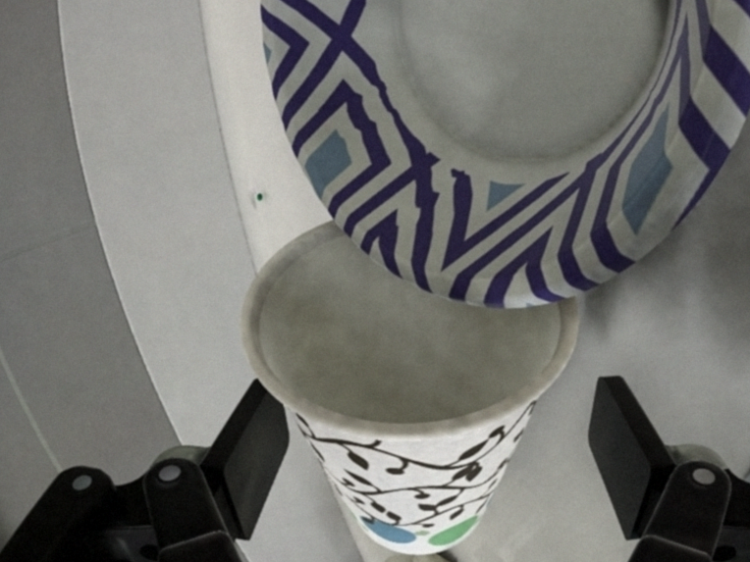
(1) How should I move, left or right, to get my gripper in line with point (30, 235)?
Solution: left
(2) What move in the plane at right angles to the fingers makes the tool tip face point (300, 221) head-on?
Solution: 76 mm left, 17 mm up
(3) How far sideways must you move the gripper to be aligned with point (19, 324)?
Solution: 281 mm left
(4) In the approach direction, what's the distance between the fingertips and point (30, 235)?
Solution: 119 mm
(5) tcp to point (19, 324) along the approach axis, how far
Solution: 99 mm
(6) What's the camera depth reading for point (300, 221)?
Solution: 254 mm
(7) In the wrist cam view, is point (30, 235) up or down from where the gripper points, and by how much?
Solution: 19 mm up
